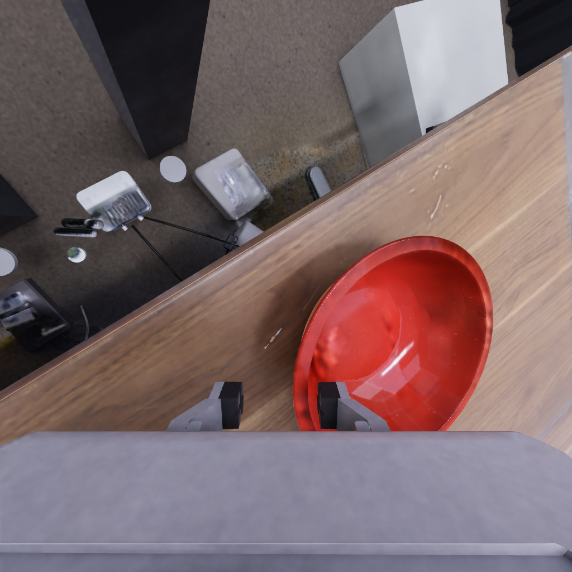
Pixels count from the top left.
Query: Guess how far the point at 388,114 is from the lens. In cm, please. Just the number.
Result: 96
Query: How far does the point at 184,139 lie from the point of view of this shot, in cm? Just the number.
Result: 88
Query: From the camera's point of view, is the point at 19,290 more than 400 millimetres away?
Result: Yes.
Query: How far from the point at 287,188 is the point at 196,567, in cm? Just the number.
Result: 110
